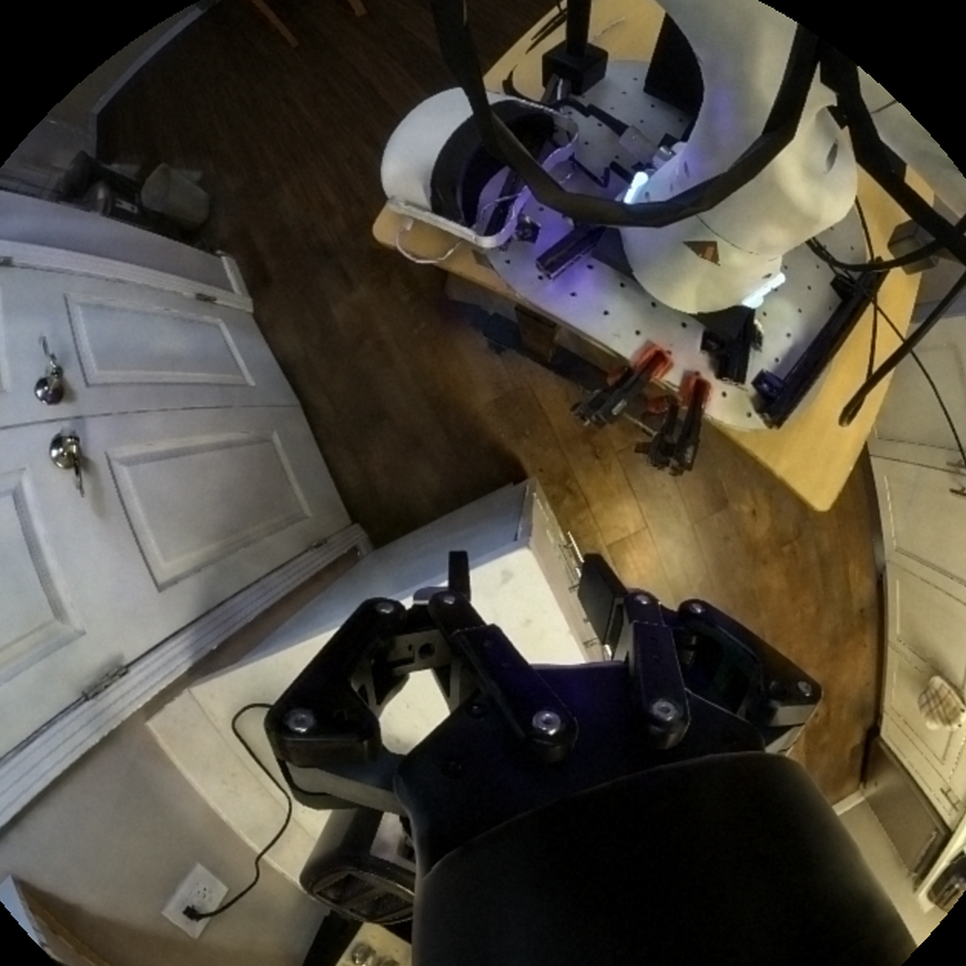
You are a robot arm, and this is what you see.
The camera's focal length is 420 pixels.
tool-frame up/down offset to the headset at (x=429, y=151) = up 32.9 centimeters
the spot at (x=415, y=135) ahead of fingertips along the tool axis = 25.6 centimeters
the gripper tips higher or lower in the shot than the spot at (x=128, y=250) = lower
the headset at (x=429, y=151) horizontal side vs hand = left
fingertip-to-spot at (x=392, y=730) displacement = left 12.1 centimeters / down 35.0 centimeters / forward 23.0 centimeters
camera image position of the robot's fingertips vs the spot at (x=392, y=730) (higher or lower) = higher
